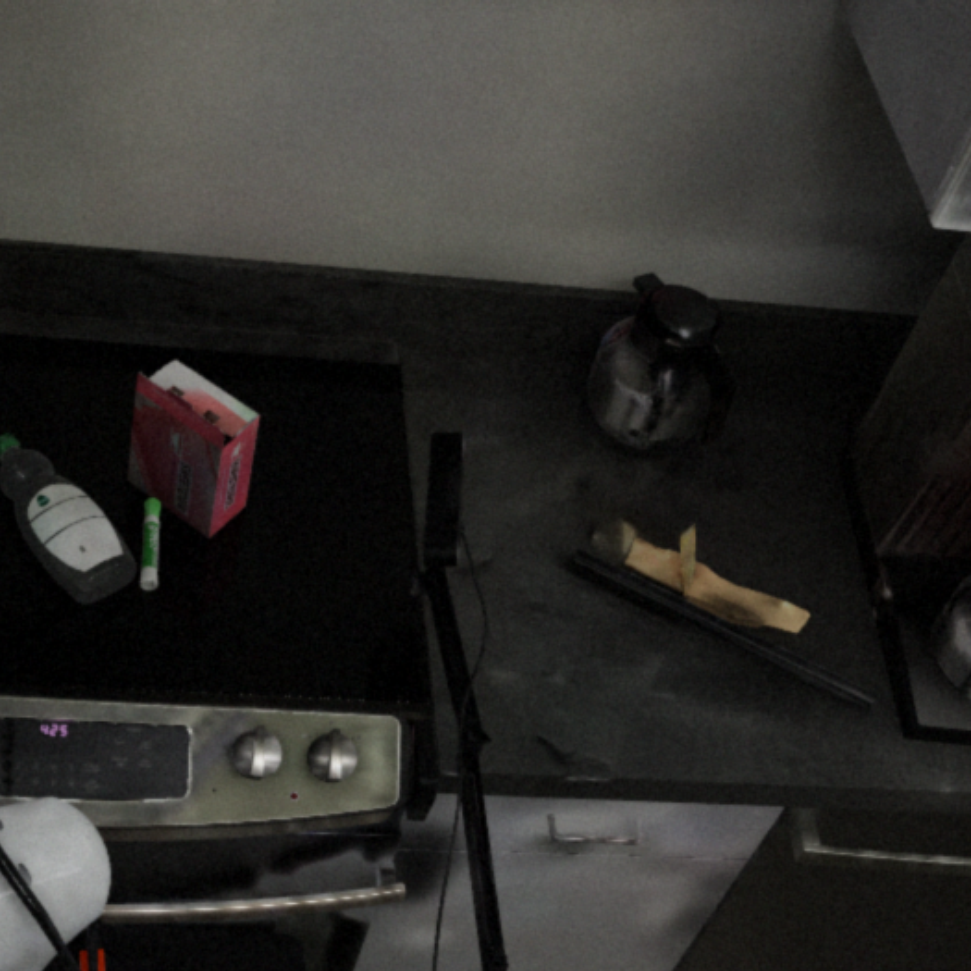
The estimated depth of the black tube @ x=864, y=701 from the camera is 6 feet.
